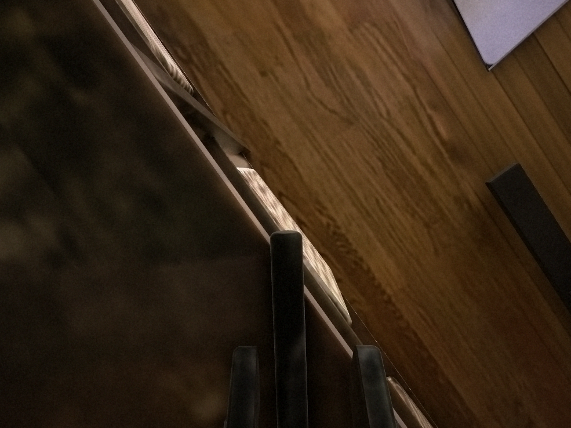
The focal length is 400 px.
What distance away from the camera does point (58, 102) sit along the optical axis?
0.125 meters

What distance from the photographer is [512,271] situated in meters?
0.900

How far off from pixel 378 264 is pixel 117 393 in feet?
2.660

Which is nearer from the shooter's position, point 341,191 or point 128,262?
point 128,262

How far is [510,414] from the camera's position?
36.71 inches

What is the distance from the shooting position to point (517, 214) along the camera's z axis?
0.817 metres

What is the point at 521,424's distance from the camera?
0.935 meters

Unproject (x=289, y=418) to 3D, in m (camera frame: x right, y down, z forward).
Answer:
(0.001, 0.063, 0.123)

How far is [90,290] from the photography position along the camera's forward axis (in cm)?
13.1

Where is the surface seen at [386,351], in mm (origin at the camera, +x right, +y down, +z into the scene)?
(232, 315, 917)

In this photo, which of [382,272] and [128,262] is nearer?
[128,262]

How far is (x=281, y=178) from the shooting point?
87.9cm

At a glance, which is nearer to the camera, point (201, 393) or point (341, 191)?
point (201, 393)

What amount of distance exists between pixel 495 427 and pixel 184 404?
1.055 metres

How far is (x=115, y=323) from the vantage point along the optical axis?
0.432 ft

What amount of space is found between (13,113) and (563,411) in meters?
1.199

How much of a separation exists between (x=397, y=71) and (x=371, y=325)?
0.565 m
